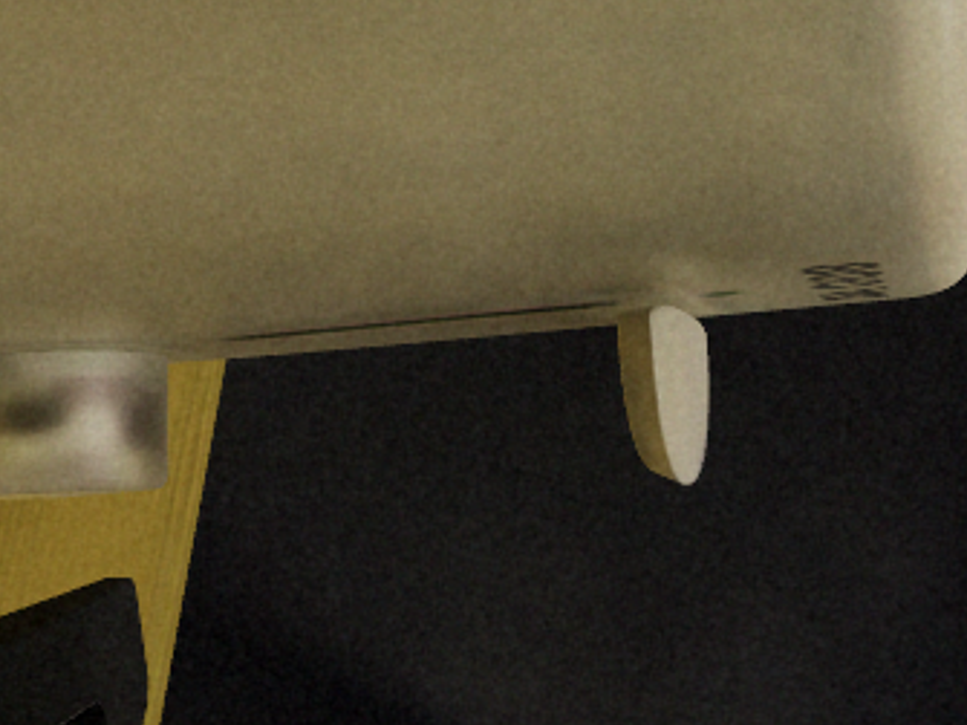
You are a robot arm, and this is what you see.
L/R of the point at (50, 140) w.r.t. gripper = left
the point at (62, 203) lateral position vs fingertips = 5 cm to the left
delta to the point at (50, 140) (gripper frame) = 5 cm to the left, then 5 cm up, then 1 cm forward
